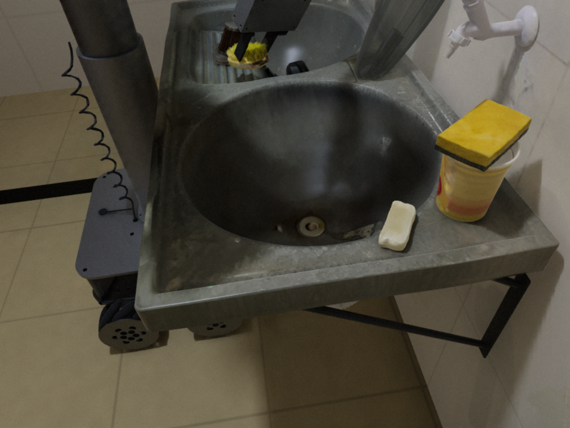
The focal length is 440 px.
For my depth test, please say which of the white wall tap at column 528, row 16 and pixel column 60, row 321 is the farther object.
pixel column 60, row 321
Estimate depth: the smoky vacuum dust cup at column 380, row 54. Use mm. Leave out the unit.
908
I want to know how far pixel column 382, row 363 is from the camera. Use mm. Leave out the unit.
1334
Can you tell if the cream drain ring at column 313, row 224 is closer to the camera than the cream soap bar at column 402, row 215? Return a boolean.
false
